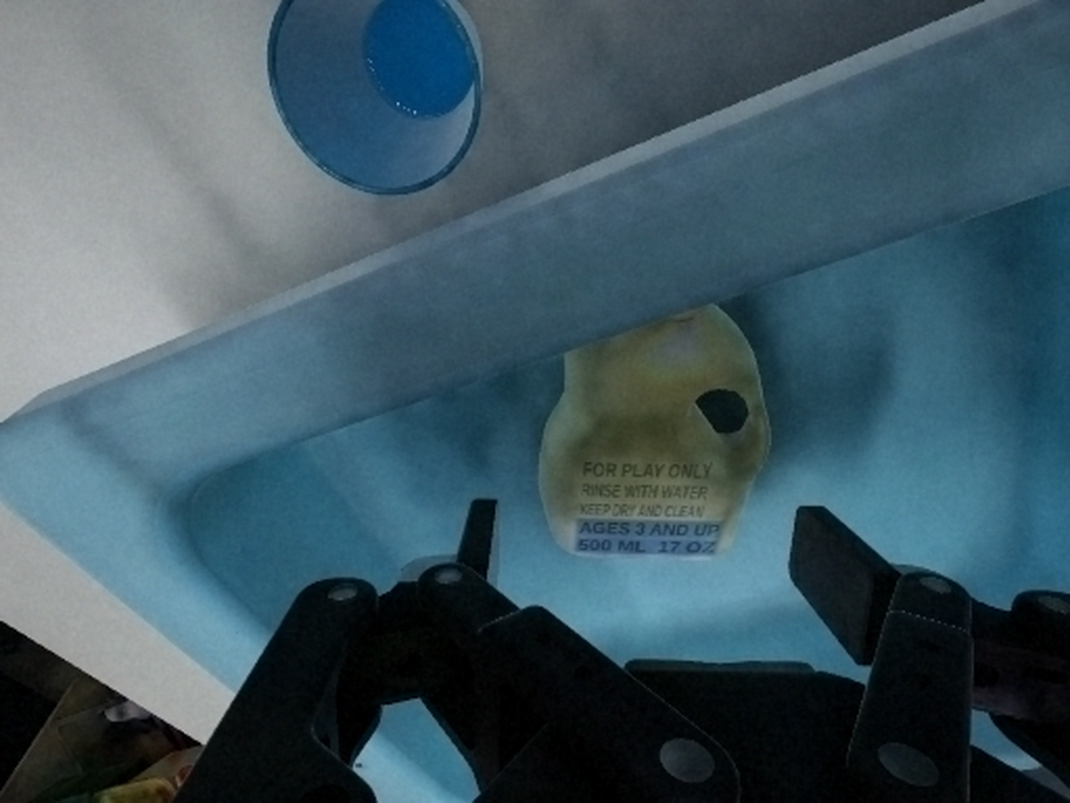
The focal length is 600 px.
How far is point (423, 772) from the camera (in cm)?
18.8
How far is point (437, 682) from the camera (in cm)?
11.2
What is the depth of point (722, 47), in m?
0.156
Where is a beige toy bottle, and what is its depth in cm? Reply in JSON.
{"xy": [644, 440], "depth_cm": 15.4}
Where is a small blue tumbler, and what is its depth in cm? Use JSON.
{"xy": [333, 76], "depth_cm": 13.9}
